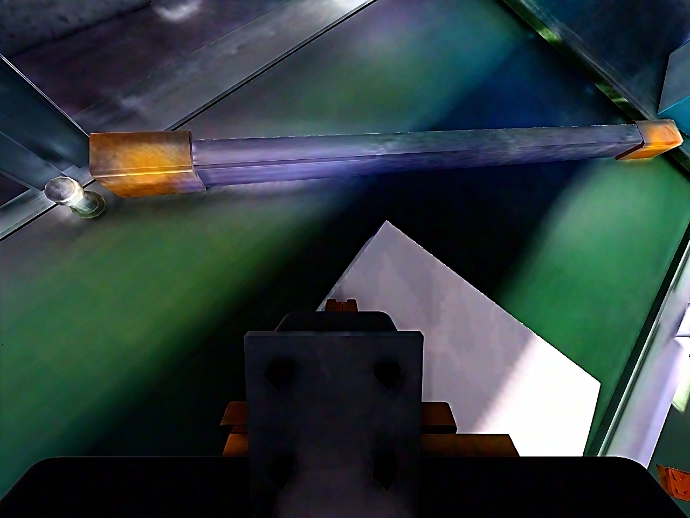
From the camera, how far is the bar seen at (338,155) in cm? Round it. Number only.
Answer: 19
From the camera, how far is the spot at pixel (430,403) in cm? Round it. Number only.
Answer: 7
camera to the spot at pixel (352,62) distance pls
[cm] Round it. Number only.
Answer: 24
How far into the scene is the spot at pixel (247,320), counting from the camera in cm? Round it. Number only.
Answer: 17
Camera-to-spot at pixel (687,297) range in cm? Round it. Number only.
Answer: 24
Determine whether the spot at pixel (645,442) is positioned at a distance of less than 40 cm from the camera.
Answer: yes
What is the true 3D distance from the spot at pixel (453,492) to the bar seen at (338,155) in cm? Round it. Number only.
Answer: 18
